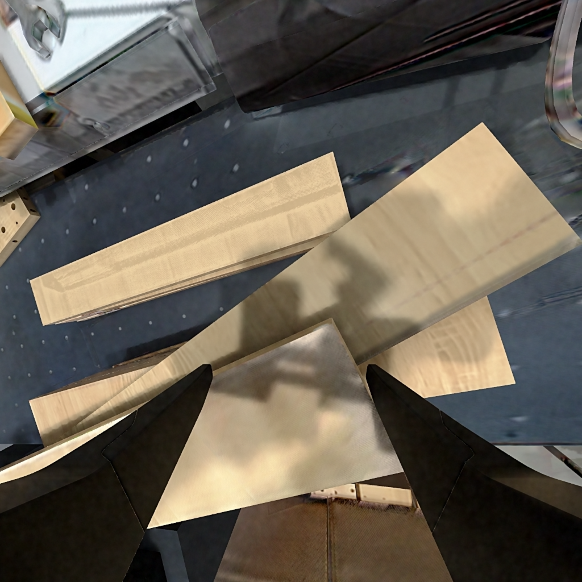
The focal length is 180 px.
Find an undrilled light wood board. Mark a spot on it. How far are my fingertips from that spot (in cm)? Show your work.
Where the fingertips would meet: pixel (287, 372), depth ≈ 10.1 cm
Undrilled light wood board: pixel (216, 225), depth ≈ 24.2 cm
Ahead = object depth - fingertip depth = 24.2 - 10.1 = 14.1 cm
Right of the fingertips ≈ -10.0 cm
Down from the fingertips ≈ -13.7 cm
Distance = √(ahead² + right² + down²) = √(14.1² + (-10.0)² + (-13.7)²) = 22.1 cm
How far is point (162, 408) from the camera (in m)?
0.07
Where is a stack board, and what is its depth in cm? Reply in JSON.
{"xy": [279, 256], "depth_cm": 24.3}
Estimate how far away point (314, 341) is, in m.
0.10
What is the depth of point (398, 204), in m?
0.12
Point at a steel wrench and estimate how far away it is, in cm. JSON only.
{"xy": [30, 24], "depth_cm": 21.1}
